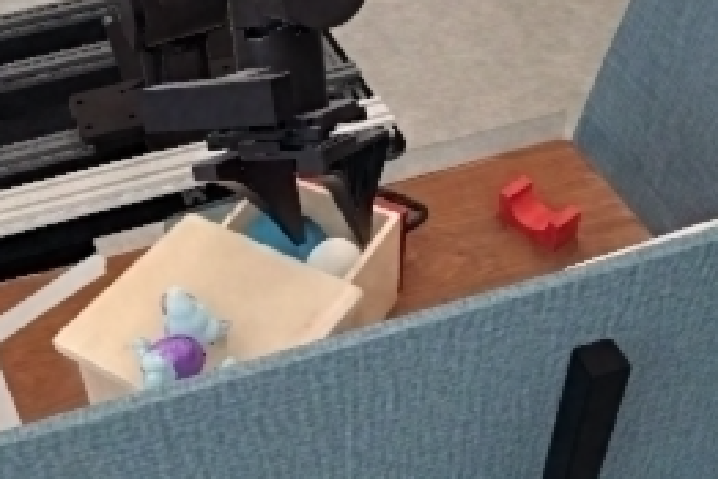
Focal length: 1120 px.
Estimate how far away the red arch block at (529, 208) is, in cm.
87.8
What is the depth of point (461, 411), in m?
0.528
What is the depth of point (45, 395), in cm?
83.1
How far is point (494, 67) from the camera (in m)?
2.190
